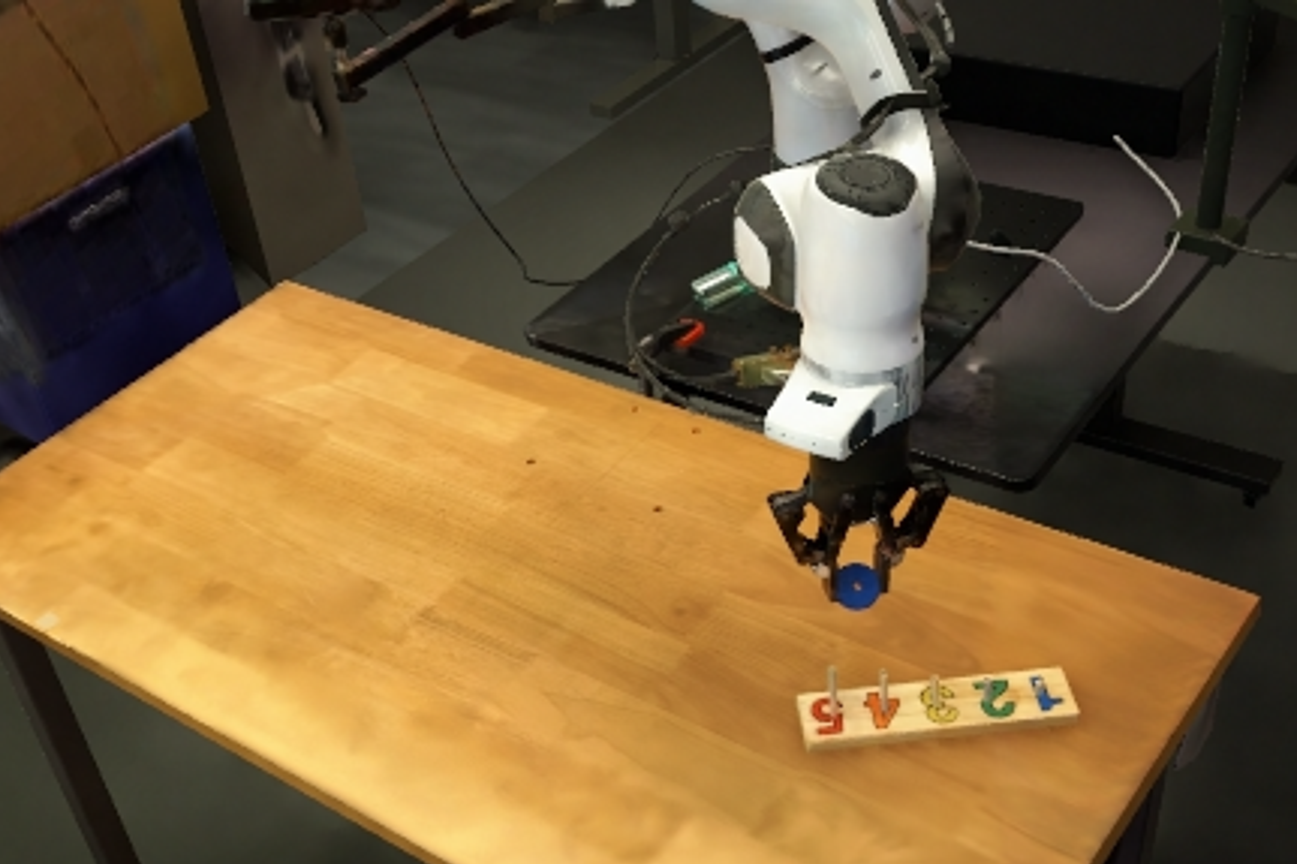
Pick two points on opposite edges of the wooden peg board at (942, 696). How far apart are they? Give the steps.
Physical size: about 21.8 cm
Edge pixels: (797, 711), (1068, 684)
Size in the image = sqrt((1068 - 797)^2 + (711 - 684)^2) = 272 px
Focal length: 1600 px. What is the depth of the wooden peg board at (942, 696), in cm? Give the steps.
Depth = focal length * physical size / size in the image = 1600 * 21.8 / 272 = 128.2 cm
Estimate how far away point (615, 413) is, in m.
1.70
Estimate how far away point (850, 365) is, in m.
1.12
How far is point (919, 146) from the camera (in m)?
1.17
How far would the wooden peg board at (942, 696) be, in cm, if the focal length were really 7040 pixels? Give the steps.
Depth = focal length * physical size / size in the image = 7040 * 21.8 / 272 = 564.2 cm
